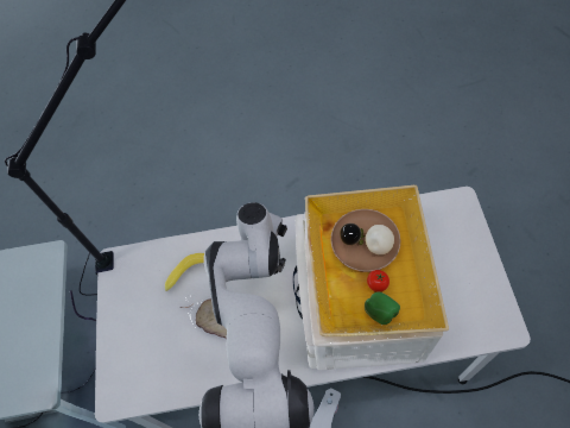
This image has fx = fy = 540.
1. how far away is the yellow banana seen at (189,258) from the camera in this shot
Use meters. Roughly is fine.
about 1.9 m
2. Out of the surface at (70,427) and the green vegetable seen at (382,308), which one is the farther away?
the surface at (70,427)
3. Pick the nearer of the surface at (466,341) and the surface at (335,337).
the surface at (335,337)
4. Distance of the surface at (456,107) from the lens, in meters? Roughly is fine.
about 3.1 m
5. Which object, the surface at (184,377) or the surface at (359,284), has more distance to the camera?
the surface at (184,377)
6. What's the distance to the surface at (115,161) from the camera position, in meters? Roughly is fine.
about 3.1 m
